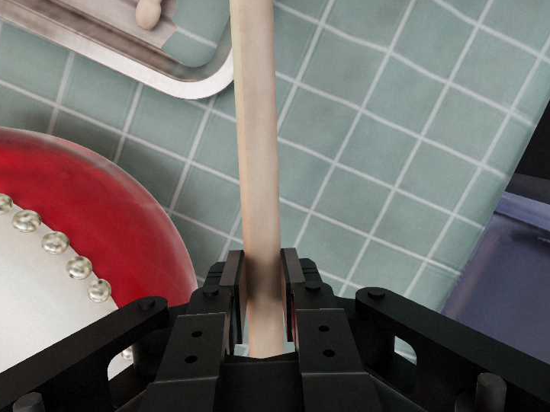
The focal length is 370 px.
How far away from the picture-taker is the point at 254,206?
0.141 meters

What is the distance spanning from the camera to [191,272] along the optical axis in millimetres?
228

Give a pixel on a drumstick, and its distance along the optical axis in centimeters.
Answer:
(147,14), 22.2 centimeters

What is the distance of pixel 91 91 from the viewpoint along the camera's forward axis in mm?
245

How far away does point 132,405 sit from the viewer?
7.1cm

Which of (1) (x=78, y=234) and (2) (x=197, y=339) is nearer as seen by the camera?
(2) (x=197, y=339)

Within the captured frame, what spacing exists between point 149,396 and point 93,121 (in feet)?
0.763

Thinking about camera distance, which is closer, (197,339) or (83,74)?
(197,339)

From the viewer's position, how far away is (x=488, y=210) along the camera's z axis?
0.267 m

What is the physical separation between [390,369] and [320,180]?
166 mm

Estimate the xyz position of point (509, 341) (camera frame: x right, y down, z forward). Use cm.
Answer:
(25.5, 14.8, 40.5)

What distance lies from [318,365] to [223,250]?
201 millimetres

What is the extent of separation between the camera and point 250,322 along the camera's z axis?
156mm

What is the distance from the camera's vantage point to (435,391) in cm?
8.9

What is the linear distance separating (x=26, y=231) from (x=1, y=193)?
0.75 inches

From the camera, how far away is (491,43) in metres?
0.240

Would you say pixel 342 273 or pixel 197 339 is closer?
pixel 197 339

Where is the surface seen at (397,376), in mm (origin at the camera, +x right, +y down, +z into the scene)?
(34, 48, 103)
